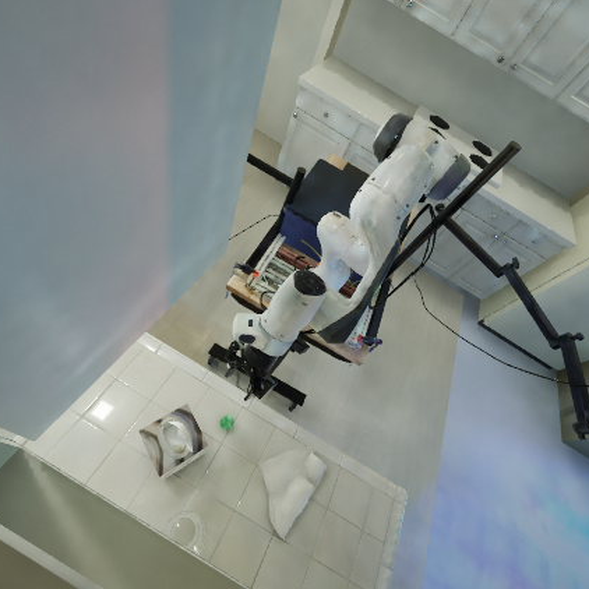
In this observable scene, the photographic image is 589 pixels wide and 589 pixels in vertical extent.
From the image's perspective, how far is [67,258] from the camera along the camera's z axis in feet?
0.78

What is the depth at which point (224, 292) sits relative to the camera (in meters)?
2.13

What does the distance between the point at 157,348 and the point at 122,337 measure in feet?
1.82

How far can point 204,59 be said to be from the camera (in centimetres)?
24.4

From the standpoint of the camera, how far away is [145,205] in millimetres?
285

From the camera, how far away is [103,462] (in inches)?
29.04

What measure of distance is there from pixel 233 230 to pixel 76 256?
2.27 meters

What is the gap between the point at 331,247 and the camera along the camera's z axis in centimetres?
95.3

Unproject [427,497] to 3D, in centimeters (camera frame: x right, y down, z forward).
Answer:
(79.3, 120.7, 184.5)

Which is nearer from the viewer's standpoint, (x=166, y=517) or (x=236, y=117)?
(x=236, y=117)

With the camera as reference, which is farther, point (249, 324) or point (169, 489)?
point (169, 489)

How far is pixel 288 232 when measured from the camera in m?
1.34

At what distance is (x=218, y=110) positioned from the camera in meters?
0.30

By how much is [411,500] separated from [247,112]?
214.9 cm

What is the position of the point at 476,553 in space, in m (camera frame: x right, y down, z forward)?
(1.040, 1.476, 1.767)

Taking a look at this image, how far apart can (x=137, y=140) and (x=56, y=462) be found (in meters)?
0.82

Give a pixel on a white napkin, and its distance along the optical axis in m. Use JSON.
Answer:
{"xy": [304, 473], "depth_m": 0.859}

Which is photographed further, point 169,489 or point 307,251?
point 307,251
